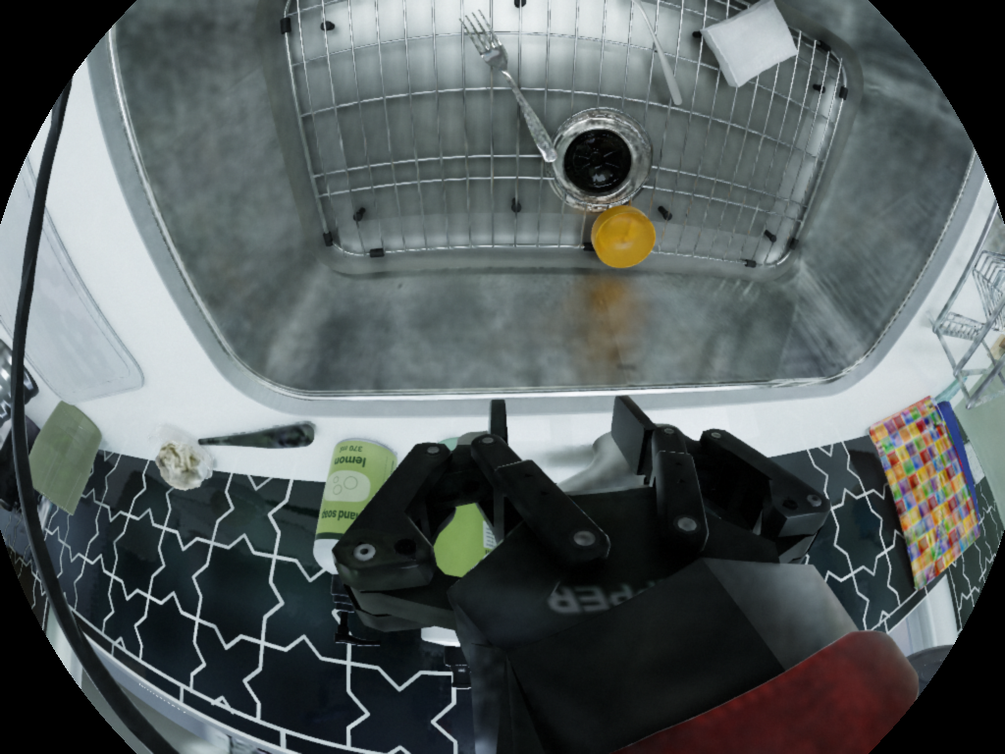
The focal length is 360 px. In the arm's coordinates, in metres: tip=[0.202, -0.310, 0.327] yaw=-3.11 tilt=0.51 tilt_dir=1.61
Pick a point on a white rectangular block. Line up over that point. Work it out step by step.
White rectangular block: at (745, 59)
Where the gripper would land: (517, 193)
Error right in the picture ≈ 0.230 m
Error up in the picture ≈ 0.204 m
Picture right, in the arm's axes = (cos(yaw), sin(yaw)) = (cos(-3.11), sin(-3.11)) = (-1.000, -0.032)
Picture up, in the arm's axes = (-sin(yaw), cos(yaw)) = (0.032, -1.000)
Move = error right * picture right + error up * picture up = 0.230 * (-1.000, -0.032) + 0.204 * (0.032, -1.000) = (-0.223, -0.211) m
Goal = tip + move = (0.202, -0.310) + (-0.223, -0.211) = (-0.021, -0.521) m
Distance to move = sqrt((-0.223)^2 + (-0.211)^2) = 0.307 m
Lined up to begin with (within 0.02 m)? 0.307 >= 0.02, so no
